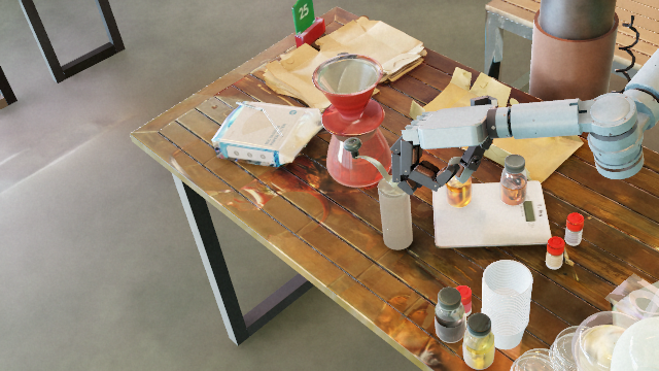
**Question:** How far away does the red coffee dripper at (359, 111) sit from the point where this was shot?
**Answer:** The red coffee dripper at (359, 111) is at a depth of 4.3 ft.

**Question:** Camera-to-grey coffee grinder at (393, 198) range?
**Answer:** The z-distance from the camera to the grey coffee grinder at (393, 198) is 4.0 ft.

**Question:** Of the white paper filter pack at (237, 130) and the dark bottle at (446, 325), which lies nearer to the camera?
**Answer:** Comparing how far the white paper filter pack at (237, 130) and the dark bottle at (446, 325) are from the camera, the nearer is the dark bottle.

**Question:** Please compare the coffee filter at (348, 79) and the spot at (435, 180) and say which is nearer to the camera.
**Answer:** Looking at the coffee filter at (348, 79) and the spot at (435, 180), the camera sits closer to the spot at (435, 180).

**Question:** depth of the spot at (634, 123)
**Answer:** The depth of the spot at (634, 123) is 3.3 ft.

